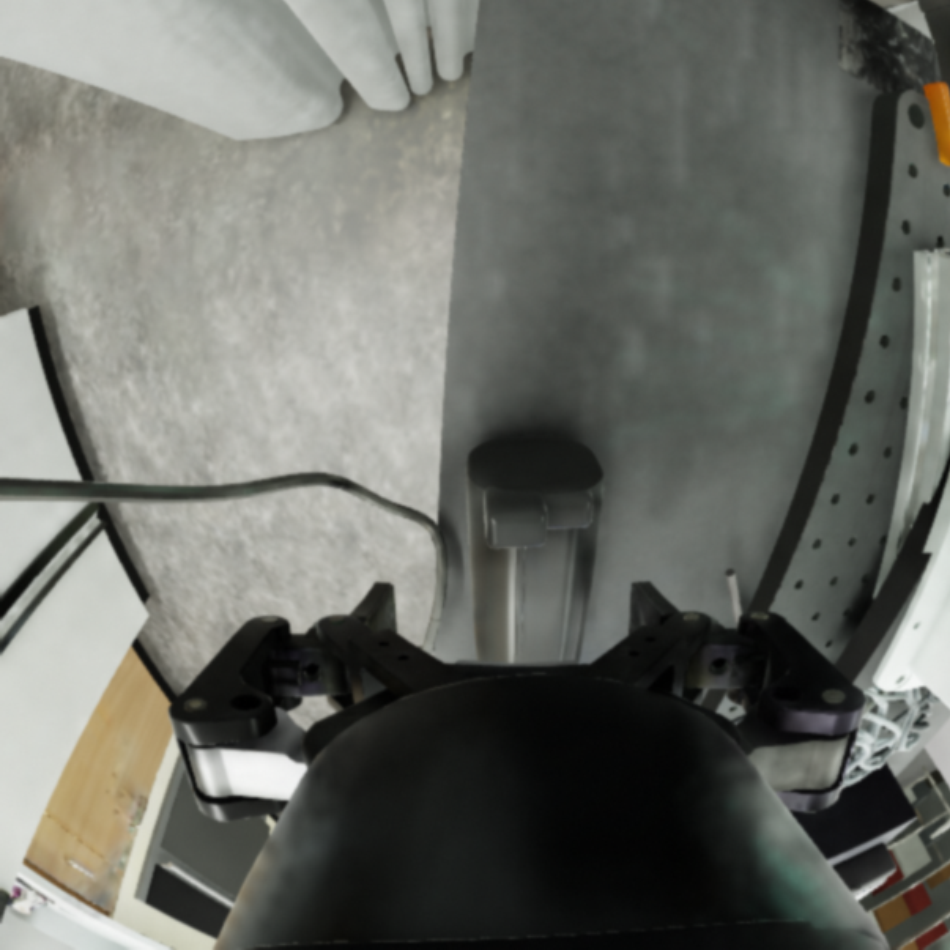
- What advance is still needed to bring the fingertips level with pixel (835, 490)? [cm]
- 1.4 cm
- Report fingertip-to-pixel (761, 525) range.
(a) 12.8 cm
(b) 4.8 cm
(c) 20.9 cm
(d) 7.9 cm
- (a)
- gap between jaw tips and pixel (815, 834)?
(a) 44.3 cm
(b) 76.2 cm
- (a)
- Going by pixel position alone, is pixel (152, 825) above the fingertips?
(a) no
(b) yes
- (a)
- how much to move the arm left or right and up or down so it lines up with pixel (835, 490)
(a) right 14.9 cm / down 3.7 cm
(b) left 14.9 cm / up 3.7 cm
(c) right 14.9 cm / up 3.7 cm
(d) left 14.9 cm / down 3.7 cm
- (c)
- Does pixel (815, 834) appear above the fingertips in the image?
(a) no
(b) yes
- (a)
